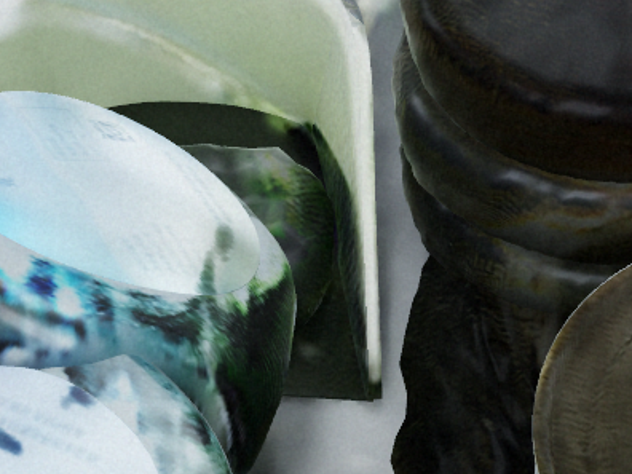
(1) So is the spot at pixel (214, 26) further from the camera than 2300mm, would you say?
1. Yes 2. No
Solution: 2. No
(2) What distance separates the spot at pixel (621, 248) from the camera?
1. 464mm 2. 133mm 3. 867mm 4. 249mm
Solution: 3. 867mm
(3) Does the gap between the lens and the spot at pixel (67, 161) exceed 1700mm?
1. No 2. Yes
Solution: 1. No
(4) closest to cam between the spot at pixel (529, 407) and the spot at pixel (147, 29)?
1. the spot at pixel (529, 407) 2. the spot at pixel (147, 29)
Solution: 1. the spot at pixel (529, 407)
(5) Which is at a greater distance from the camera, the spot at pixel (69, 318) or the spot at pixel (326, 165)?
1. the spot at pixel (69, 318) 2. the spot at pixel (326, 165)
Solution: 2. the spot at pixel (326, 165)
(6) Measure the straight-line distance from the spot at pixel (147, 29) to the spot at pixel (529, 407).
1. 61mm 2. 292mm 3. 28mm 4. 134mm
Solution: 2. 292mm
